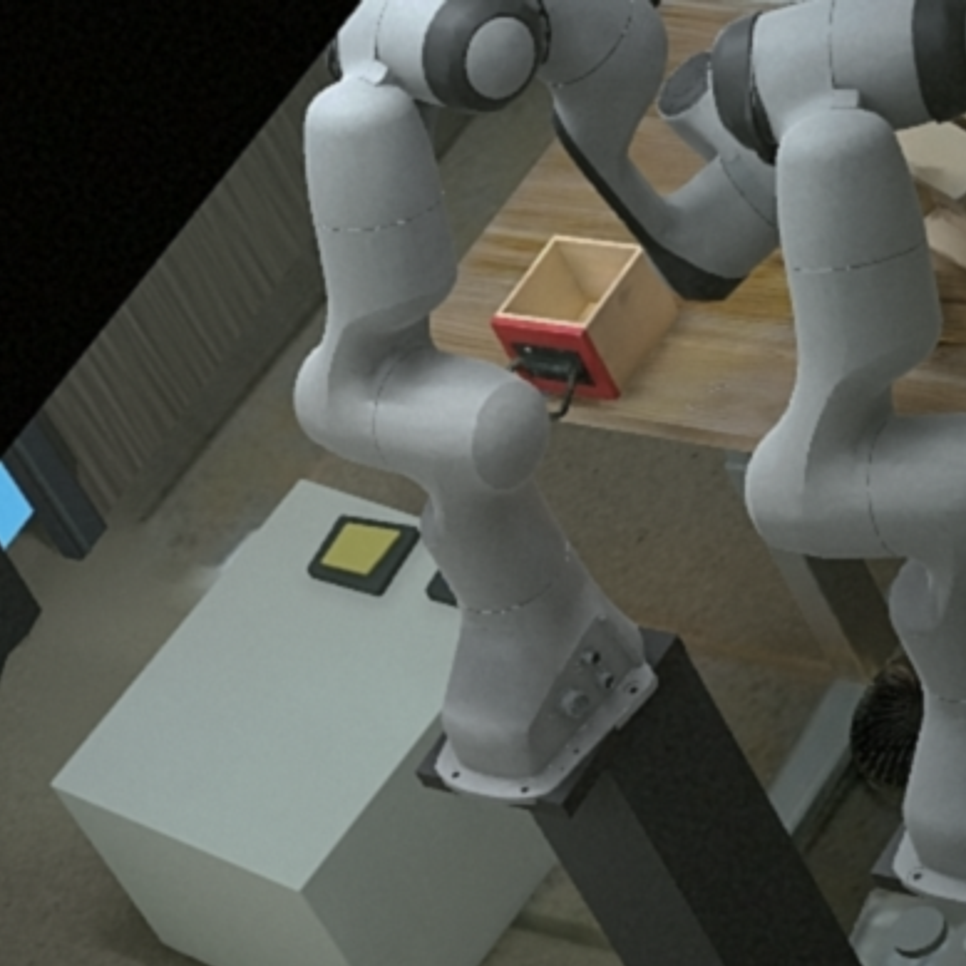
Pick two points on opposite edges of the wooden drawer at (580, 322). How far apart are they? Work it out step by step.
True size ≈ 14.4 cm
Opposite edges: (521, 279), (640, 366)
Size in the image = √((640 - 521)² + (366 - 279)²) = 147 px
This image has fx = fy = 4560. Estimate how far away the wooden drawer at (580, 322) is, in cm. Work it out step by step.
Depth = focal length · true size / size in the image = 4560 · 14.4 / 147 = 446.7 cm
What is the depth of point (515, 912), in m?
5.198
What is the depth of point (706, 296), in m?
4.006
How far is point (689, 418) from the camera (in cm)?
427.7
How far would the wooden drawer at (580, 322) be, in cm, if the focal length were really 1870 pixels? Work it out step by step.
Depth = focal length · true size / size in the image = 1870 · 14.4 / 147 = 183.2 cm
